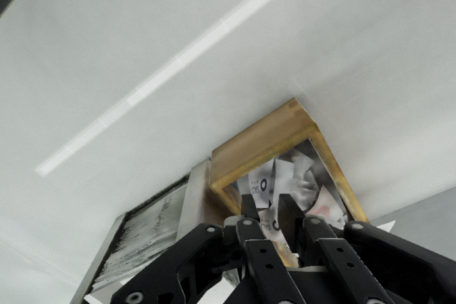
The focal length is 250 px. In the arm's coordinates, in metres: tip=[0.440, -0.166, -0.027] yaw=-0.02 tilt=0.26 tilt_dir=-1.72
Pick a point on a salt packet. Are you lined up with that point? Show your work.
Salt packet: at (259, 195)
Going straight down, the gripper lands at: (259, 183)
Offset right in the image ≈ 0.000 m
Offset up in the image ≈ -0.010 m
Image right, in the arm's axes = (cos(yaw), sin(yaw)) = (cos(-0.02), sin(-0.02)) = (1.000, -0.020)
Image up, in the arm's axes = (-sin(yaw), cos(yaw)) = (0.020, 1.000)
Move = offset right · image right + offset up · image up = 0.000 · (1.000, -0.020) + (-0.010) · (0.020, 1.000) = (0.000, -0.010) m
Goal = tip + move = (0.440, -0.166) + (0.000, -0.010) = (0.440, -0.176) m
Distance to move = √(0.000² + (-0.010)²) = 0.010 m
Lined up (within 0.02 m)? 0.010 < 0.02, so yes
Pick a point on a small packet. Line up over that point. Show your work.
Small packet: at (286, 178)
Going straight down, the gripper lands at: (259, 183)
Offset right in the image ≈ 0.021 m
Offset up in the image ≈ 0.002 m
Image right, in the arm's axes = (cos(yaw), sin(yaw)) = (cos(-0.02), sin(-0.02)) = (1.000, -0.020)
Image up, in the arm's axes = (-sin(yaw), cos(yaw)) = (0.020, 1.000)
Move = offset right · image right + offset up · image up = 0.021 · (1.000, -0.020) + 0.002 · (0.020, 1.000) = (0.021, 0.002) m
Goal = tip + move = (0.440, -0.166) + (0.021, 0.002) = (0.461, -0.164) m
Distance to move = √(0.021² + 0.002²) = 0.021 m
Already lined up (within 0.02 m)? 0.021 ≥ 0.02, so no
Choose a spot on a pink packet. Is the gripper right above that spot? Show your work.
Pink packet: at (322, 206)
Going straight down, the gripper lands at: (259, 183)
Offset right in the image ≈ 0.056 m
Offset up in the image ≈ -0.026 m
Image right, in the arm's axes = (cos(yaw), sin(yaw)) = (cos(-0.02), sin(-0.02)) = (1.000, -0.020)
Image up, in the arm's axes = (-sin(yaw), cos(yaw)) = (0.020, 1.000)
Move = offset right · image right + offset up · image up = 0.056 · (1.000, -0.020) + (-0.026) · (0.020, 1.000) = (0.055, -0.027) m
Goal = tip + move = (0.440, -0.166) + (0.055, -0.027) = (0.495, -0.193) m
Distance to move = √(0.055² + (-0.027)²) = 0.061 m
Lined up (within 0.02 m)? 0.061 ≥ 0.02, so no
